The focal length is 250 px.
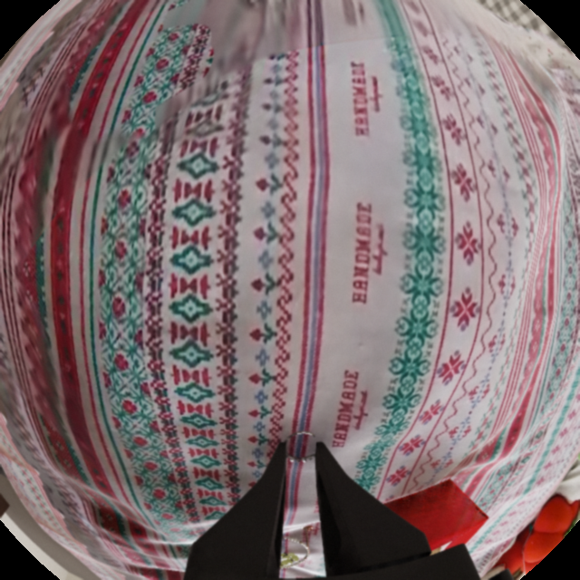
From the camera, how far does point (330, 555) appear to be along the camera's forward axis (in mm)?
62

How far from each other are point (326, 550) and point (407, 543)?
55 millimetres

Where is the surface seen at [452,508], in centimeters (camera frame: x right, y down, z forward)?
(13.2, 17.8, 12.1)

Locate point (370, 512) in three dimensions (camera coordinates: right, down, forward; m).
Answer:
(0.023, 0.065, 0.051)

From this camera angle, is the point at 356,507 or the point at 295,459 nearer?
the point at 356,507

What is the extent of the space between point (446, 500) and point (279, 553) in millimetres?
166

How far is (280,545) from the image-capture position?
67 mm

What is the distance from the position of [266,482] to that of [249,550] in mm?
34

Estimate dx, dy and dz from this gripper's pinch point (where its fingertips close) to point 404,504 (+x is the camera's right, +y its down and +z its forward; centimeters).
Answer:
(8.7, 9.3, 3.0)

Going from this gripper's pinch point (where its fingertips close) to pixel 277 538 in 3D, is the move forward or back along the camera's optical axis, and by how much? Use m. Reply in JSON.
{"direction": "back", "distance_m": 0.040}

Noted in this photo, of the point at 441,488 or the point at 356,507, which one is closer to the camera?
the point at 356,507

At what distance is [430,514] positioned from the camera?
12.3cm

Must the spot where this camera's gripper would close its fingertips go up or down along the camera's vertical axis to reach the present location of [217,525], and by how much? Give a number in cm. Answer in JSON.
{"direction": "up", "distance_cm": 1.6}

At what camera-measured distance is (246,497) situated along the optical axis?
0.061 metres

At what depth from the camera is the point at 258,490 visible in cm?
6.6

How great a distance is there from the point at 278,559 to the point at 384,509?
0.056 m

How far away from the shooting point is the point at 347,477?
73 mm

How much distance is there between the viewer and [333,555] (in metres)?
0.062

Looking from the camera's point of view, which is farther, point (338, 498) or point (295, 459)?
point (295, 459)

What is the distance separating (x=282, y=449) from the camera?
9.9cm

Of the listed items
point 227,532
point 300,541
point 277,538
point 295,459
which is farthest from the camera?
point 300,541

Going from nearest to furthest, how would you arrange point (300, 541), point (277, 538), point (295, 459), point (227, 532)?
point (227, 532) < point (277, 538) < point (295, 459) < point (300, 541)

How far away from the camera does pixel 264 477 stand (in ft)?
0.246

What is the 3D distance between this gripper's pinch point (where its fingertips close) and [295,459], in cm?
0.7

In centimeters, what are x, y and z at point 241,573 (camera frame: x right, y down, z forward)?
(-1.1, 6.3, 3.0)

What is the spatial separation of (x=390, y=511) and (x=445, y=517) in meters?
0.161

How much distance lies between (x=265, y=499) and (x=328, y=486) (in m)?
0.025
